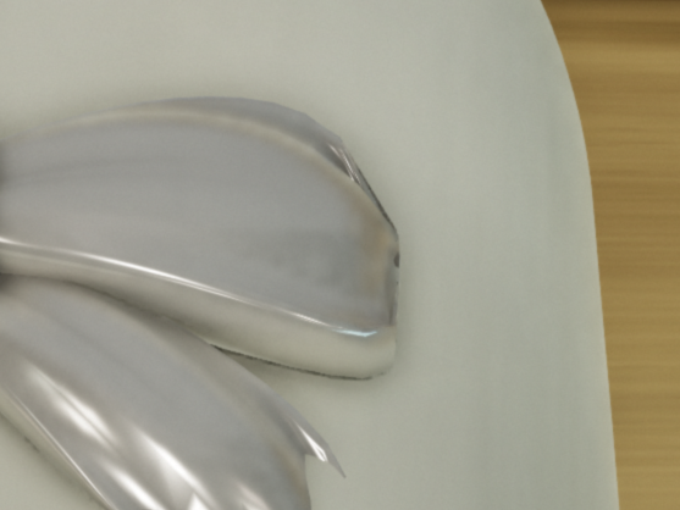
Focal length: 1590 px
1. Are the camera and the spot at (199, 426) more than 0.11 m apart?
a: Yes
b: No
b
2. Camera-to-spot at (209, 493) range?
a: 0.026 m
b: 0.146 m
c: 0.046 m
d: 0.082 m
d
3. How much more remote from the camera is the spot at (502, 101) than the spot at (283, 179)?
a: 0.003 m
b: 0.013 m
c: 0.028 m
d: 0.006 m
c
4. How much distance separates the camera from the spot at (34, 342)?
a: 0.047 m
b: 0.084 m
b
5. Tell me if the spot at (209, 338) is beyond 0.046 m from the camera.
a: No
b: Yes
b
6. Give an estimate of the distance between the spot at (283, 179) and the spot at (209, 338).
0.010 m.
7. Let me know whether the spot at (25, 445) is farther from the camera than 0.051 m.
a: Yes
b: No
a
